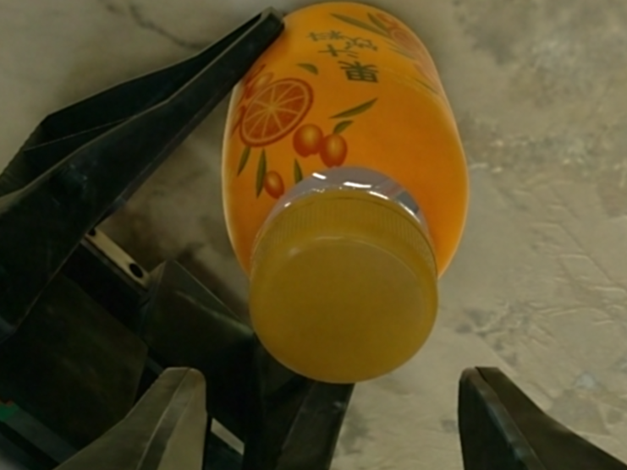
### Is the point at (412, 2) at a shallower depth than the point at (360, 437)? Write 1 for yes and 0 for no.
1

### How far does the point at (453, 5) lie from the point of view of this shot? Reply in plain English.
The camera sees the point at (453, 5) at a depth of 11.3 inches.

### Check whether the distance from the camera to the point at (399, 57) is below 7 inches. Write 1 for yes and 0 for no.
0

